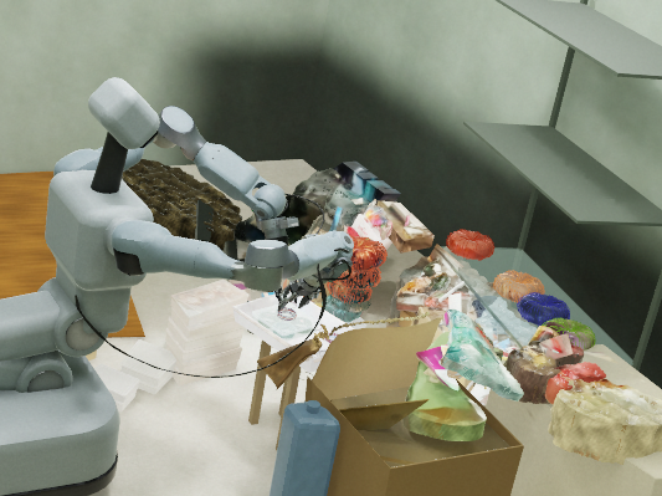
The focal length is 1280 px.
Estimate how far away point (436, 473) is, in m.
3.238
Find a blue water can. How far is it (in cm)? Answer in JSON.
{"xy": [318, 434], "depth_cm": 330.7}
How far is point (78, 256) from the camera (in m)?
3.197
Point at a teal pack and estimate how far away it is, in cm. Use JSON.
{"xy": [466, 336], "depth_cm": 348.5}
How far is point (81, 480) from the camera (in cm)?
330.5
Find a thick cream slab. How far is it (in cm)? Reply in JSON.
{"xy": [606, 424], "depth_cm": 331.4}
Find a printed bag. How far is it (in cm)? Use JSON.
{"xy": [426, 358], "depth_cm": 353.1}
